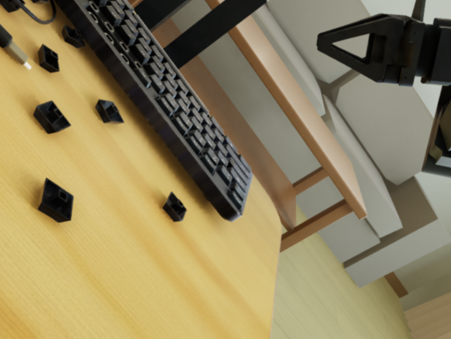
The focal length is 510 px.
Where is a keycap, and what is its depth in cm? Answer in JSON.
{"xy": [53, 125], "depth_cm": 29.4}
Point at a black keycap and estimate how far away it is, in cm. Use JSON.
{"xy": [74, 40], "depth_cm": 36.8}
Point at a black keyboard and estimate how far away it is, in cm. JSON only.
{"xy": [155, 86], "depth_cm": 40.9}
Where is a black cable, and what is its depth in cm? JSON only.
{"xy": [1, 39], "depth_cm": 28.9}
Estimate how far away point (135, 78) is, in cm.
38.5
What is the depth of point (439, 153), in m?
0.74
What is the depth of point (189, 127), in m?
0.42
